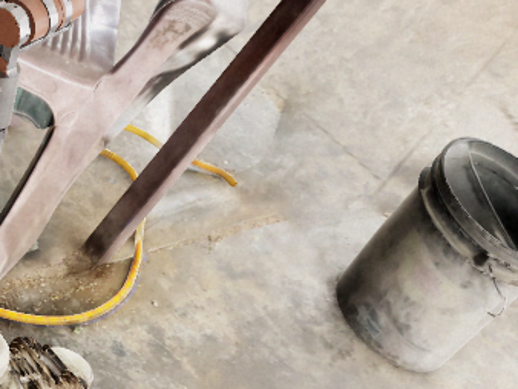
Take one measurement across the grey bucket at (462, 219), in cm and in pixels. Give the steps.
True size ≈ 29.0 cm
Opposite edges: (392, 212), (510, 304)
Apparent size = √((510 - 392)² + (304 - 212)²) = 150 px
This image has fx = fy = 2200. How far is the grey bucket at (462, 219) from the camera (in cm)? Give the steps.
Distance from the camera = focal length · true size / apparent size = 2200 · 29.0 / 150 = 425.3 cm
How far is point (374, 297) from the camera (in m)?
4.349
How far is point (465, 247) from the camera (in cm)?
418.3
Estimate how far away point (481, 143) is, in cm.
434.9
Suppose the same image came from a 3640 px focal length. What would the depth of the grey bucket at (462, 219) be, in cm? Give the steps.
Distance from the camera = focal length · true size / apparent size = 3640 · 29.0 / 150 = 703.7 cm
